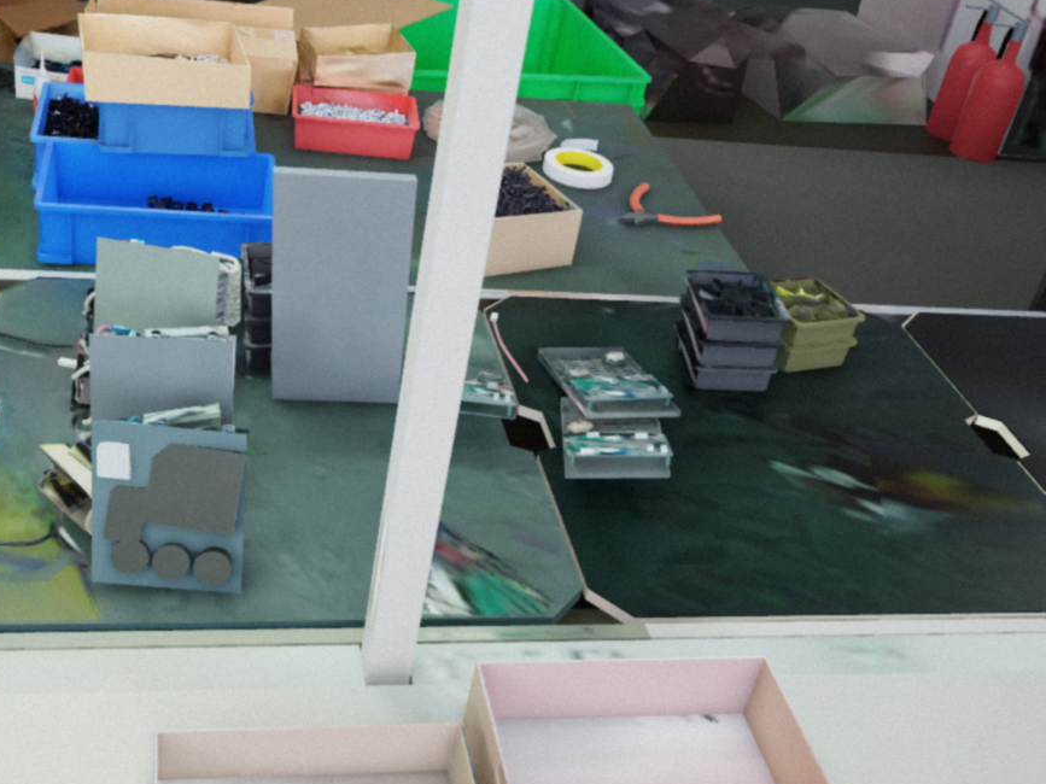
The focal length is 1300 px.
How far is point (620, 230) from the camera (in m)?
1.96
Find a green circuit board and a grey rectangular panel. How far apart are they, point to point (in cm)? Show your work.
Green circuit board: at (590, 390), depth ~ 148.1 cm
Grey rectangular panel: at (333, 245), depth ~ 135.0 cm
Difference in the image plane ~ 32.0 cm
Depth difference = 148.1 - 135.0 = 13.1 cm
Straight-line distance = sqrt(difference in the image plane**2 + depth difference**2) = sqrt(32.0**2 + 13.1**2) = 34.6 cm
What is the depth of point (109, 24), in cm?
179.2
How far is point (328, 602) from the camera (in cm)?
120.7
